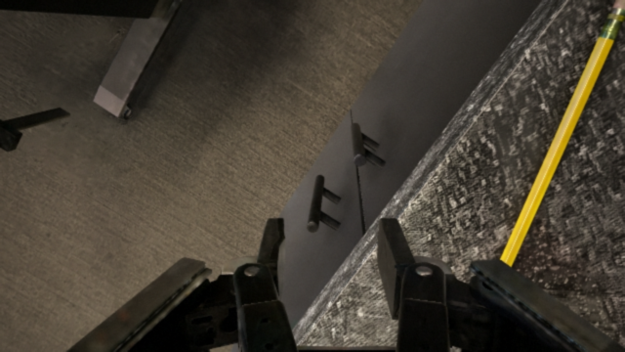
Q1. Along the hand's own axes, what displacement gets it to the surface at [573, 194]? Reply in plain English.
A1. The fingertips will meet the surface at [573, 194] after a gripper-frame move of 149mm right, 17mm down and 86mm forward.

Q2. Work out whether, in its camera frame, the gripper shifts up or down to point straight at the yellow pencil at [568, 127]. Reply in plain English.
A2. In the camera picture, the jaws need to travel toward the yellow pencil at [568, 127] by going up.

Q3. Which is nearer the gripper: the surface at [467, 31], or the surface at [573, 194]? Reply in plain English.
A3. Considering the surface at [467, 31] and the surface at [573, 194], the one nearest the gripper tips turns out to be the surface at [573, 194].

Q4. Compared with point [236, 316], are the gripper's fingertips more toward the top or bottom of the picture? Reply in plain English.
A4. The gripper's fingertips are closer to the top edge than point [236, 316].

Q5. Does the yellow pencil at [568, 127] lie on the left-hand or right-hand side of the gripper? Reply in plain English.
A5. In the photo, the yellow pencil at [568, 127] is found to the right of the gripper.

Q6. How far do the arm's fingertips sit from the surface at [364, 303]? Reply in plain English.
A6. Straight-line range from the fingertips to the surface at [364, 303]: 135mm.

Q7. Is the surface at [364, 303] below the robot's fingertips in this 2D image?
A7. Yes.

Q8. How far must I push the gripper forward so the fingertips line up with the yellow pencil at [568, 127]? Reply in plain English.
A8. Only counting the approach direction, the yellow pencil at [568, 127] is forward of the fingertip plane by 81mm.

